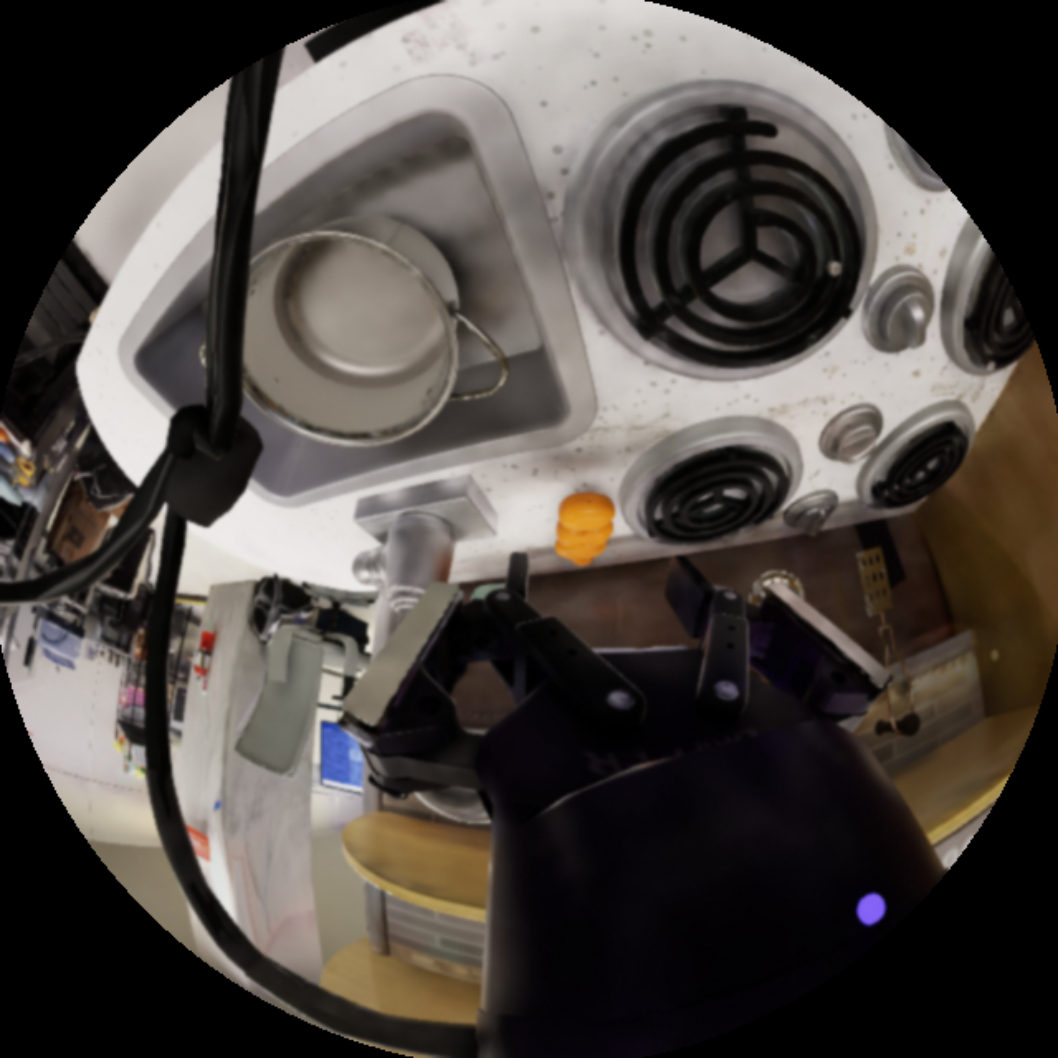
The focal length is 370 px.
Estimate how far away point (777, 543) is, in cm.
29.9
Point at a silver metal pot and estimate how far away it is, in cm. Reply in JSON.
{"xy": [387, 291], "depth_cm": 17.5}
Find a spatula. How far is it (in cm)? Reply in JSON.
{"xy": [876, 604], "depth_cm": 19.3}
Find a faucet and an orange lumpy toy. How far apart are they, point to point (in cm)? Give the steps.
Faucet: at (455, 508), depth ≈ 22.8 cm
Orange lumpy toy: at (582, 544), depth ≈ 25.7 cm
Offset across the image ≈ 8.6 cm
Depth offset = 25.7 - 22.8 = 2.9 cm
Total distance = √(offset across the image² + depth offset²) = √(8.6² + 2.9²) = 9.1 cm
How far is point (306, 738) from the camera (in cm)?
108.7
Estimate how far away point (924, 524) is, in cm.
23.5
